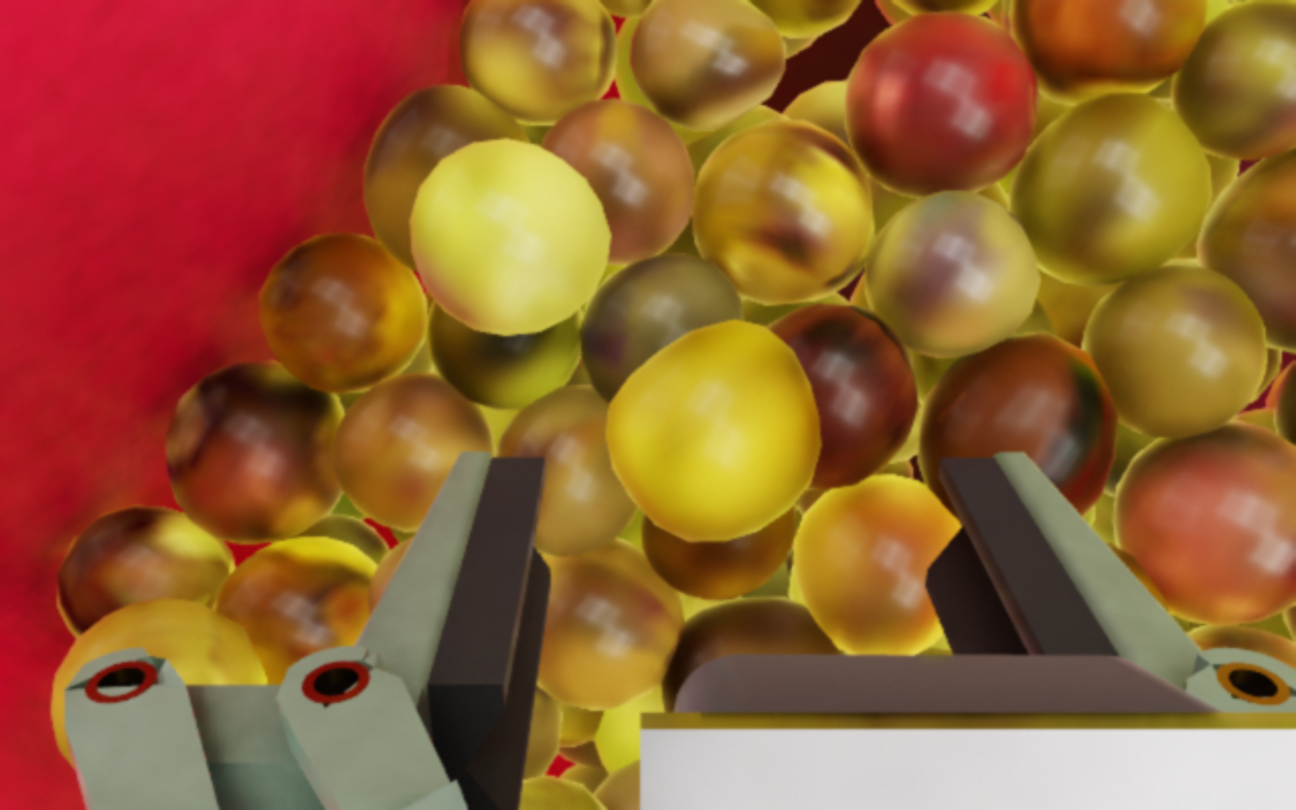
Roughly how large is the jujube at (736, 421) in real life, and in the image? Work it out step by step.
Physical span ~ 3.5 cm
Edges: (629, 494), (805, 376)
Span in the image = sqrt((805 - 629)**2 + (494 - 376)**2) = 212 px
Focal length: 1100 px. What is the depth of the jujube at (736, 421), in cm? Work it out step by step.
Depth = focal length * physical span / span in the image = 1100 * 3.5 / 212 = 18.2 cm
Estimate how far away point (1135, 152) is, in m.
0.193
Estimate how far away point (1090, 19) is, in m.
0.196
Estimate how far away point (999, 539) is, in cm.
13.3
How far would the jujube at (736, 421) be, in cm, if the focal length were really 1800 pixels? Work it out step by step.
Depth = focal length * physical span / span in the image = 1800 * 3.5 / 212 = 29.7 cm
